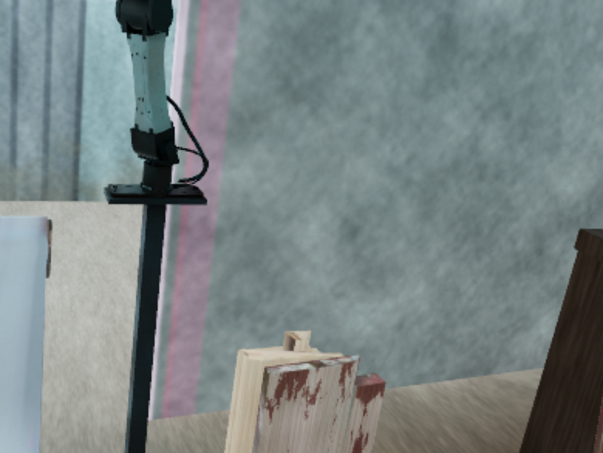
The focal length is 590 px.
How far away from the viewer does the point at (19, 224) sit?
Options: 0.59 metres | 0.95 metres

0.95 metres

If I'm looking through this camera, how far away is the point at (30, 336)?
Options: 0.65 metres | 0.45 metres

0.65 metres

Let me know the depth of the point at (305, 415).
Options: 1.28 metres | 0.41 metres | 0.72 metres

1.28 metres

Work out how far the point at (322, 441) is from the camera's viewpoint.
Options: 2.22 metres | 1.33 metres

1.33 metres

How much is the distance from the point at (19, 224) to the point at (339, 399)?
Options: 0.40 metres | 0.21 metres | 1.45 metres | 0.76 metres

0.76 metres

